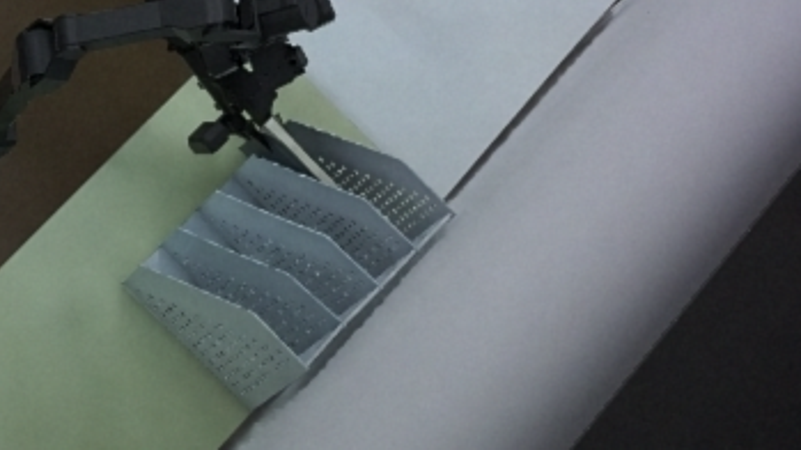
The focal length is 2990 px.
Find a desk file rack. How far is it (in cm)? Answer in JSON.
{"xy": [253, 327], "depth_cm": 403.0}
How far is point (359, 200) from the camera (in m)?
4.132
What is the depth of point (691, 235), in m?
2.330
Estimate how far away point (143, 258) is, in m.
4.243
